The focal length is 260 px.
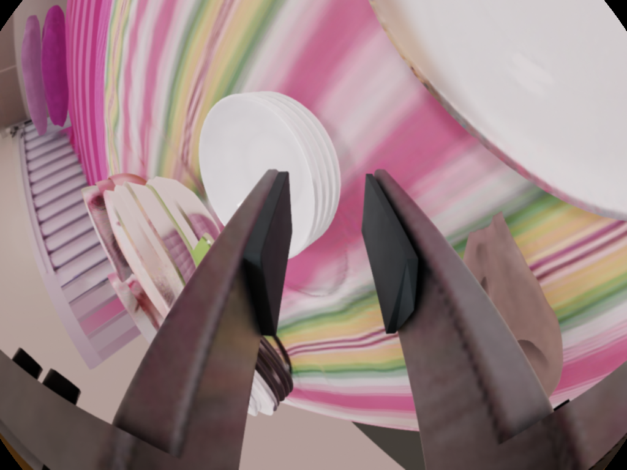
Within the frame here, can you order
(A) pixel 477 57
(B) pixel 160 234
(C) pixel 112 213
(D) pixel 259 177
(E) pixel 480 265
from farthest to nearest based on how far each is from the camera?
(C) pixel 112 213 > (B) pixel 160 234 > (D) pixel 259 177 > (E) pixel 480 265 > (A) pixel 477 57

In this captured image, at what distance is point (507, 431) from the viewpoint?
1.4cm

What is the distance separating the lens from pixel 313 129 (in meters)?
0.088

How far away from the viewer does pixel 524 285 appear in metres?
0.077

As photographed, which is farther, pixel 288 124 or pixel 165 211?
pixel 165 211

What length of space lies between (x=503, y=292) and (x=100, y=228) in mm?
326

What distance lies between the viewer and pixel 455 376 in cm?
2.5

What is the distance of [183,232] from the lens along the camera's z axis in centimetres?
17.4

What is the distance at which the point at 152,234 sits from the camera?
0.155 metres

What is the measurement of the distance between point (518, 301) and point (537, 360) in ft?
0.135

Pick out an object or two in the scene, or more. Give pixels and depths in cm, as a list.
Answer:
- purple cushion (56, 97): 69.5 cm

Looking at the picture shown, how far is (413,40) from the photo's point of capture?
60mm

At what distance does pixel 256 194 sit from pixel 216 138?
8.1 centimetres

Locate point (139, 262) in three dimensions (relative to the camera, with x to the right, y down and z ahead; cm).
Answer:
(-17.8, 2.9, 22.2)

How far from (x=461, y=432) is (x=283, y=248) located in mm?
54

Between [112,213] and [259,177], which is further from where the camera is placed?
[112,213]

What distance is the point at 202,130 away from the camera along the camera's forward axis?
112mm

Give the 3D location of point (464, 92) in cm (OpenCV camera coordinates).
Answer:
(4.6, -4.3, 6.1)
